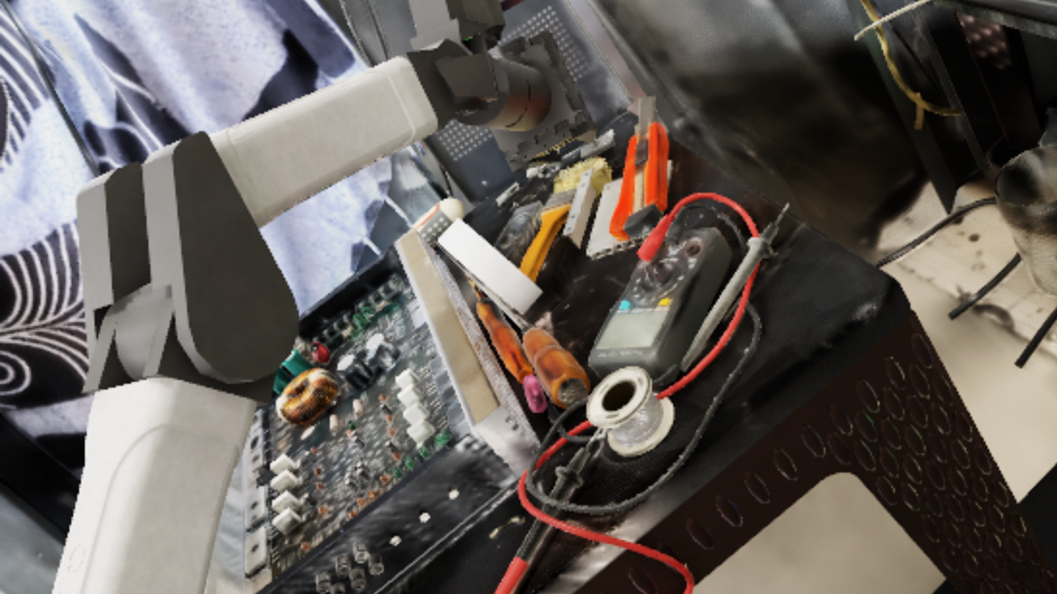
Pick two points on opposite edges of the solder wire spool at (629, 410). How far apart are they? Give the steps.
Physical span ≈ 5.4 cm
Edge pixels: (603, 378), (657, 445)
Span in pixels = √((657 − 603)² + (445 − 378)²) = 86 px
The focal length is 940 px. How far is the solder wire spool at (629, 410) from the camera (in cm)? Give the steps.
Depth = focal length × physical span ÷ span in pixels = 940 × 5.4 ÷ 86 = 59.0 cm
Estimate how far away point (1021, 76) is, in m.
0.979
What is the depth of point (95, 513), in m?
0.419
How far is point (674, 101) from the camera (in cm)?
100.8
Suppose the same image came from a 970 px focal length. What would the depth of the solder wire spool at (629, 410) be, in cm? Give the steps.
Depth = focal length × physical span ÷ span in pixels = 970 × 5.4 ÷ 86 = 60.9 cm
